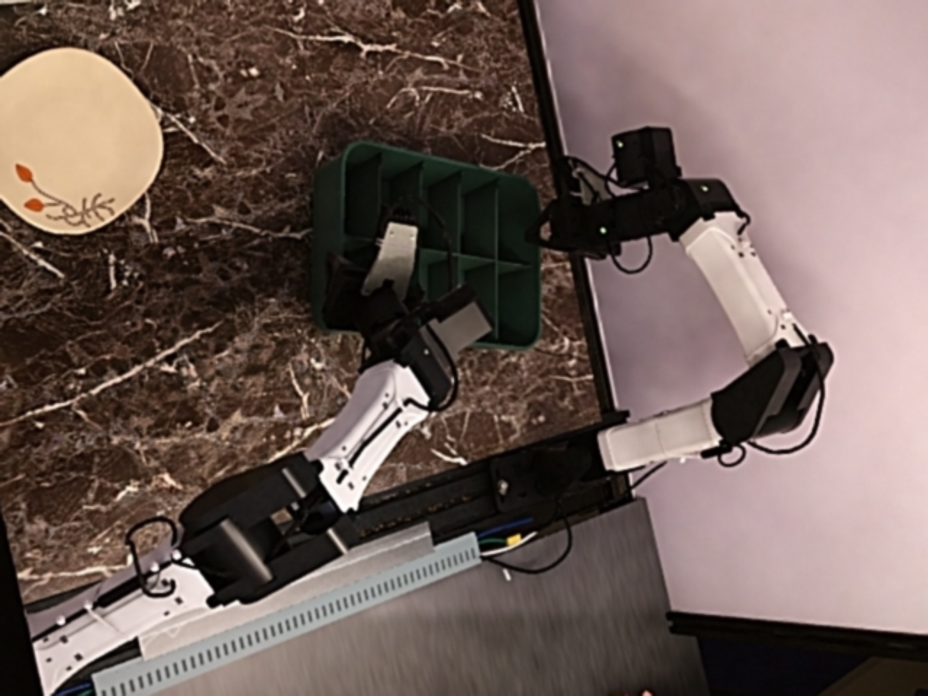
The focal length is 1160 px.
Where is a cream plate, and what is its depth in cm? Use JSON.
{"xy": [65, 163], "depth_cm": 122.8}
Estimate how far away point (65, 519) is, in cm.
119.5
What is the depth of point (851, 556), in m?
1.460
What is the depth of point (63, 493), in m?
1.196
